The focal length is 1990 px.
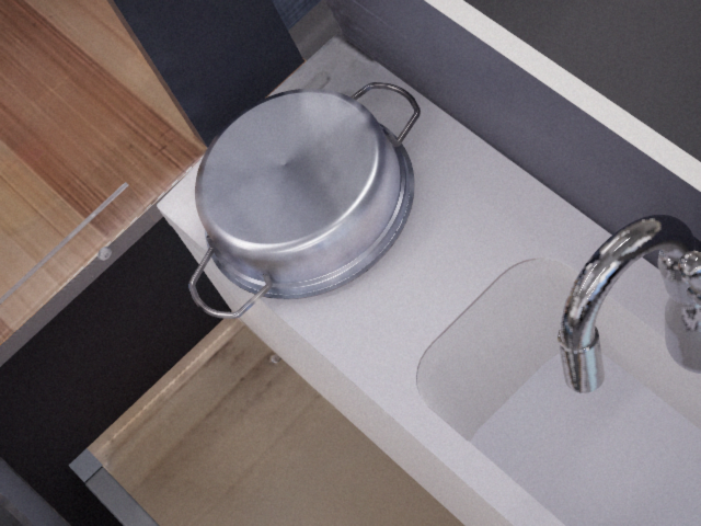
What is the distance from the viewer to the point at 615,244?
717mm

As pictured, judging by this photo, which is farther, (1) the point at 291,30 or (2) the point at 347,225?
(1) the point at 291,30

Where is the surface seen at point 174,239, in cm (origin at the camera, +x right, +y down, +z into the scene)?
(-8.5, -1.1, 96.2)

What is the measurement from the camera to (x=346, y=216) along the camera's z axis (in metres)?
0.853

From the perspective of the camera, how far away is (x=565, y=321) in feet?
2.381

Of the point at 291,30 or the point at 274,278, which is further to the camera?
the point at 291,30

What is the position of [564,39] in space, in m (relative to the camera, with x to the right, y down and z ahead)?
(0.170, -0.177, 1.587)

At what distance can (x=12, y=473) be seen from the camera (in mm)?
990

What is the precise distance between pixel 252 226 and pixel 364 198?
0.051 meters

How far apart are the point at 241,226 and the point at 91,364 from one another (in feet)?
0.482

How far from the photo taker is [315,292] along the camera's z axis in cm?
87.3

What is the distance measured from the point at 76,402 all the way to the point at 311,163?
0.642 ft

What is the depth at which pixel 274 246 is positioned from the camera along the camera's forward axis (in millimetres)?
856

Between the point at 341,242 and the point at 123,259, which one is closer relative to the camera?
the point at 341,242

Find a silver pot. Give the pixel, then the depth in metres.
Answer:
[302,152], 0.876 metres

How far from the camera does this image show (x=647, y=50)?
155.6cm

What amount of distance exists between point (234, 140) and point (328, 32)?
78.7 cm

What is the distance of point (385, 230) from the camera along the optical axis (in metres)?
0.872
